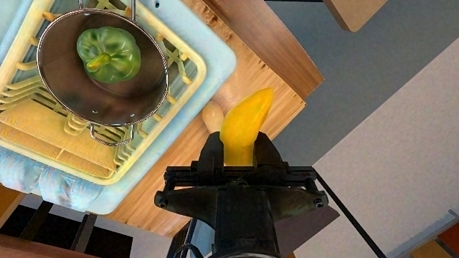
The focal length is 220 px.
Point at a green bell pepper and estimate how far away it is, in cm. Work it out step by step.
Pixel: (116, 61)
Edge pixels: (108, 26), (108, 82)
Size in the image = 82 - 26 = 56 px
Actual size ~ 4.5 cm
Depth = focal length * actual size / size in the image = 220 * 4.5 / 56 = 17.7 cm
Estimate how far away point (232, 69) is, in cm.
22.1
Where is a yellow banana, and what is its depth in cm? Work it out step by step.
Pixel: (249, 115)
Edge pixels: (223, 118), (259, 130)
Size in the image = sqrt((259 - 223)**2 + (130 - 118)**2) = 38 px
Actual size ~ 2.7 cm
Depth = focal length * actual size / size in the image = 220 * 2.7 / 38 = 15.6 cm
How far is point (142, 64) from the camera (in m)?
0.24
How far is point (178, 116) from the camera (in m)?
0.23
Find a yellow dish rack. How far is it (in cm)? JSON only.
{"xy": [67, 137], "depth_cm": 22.8}
